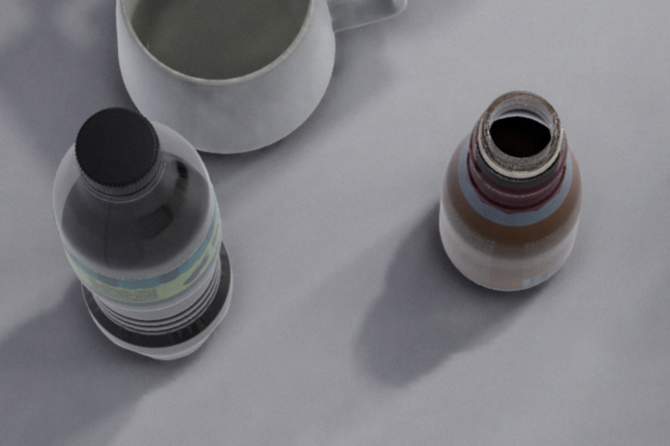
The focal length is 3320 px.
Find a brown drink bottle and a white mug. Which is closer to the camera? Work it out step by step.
Brown drink bottle: at (490, 172), depth ≈ 129.7 cm
White mug: at (207, 8), depth ≈ 145.7 cm
Depths: 129.7 < 145.7
Closer: brown drink bottle
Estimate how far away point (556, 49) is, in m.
1.459
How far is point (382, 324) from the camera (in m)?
1.427
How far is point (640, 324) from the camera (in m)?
1.428
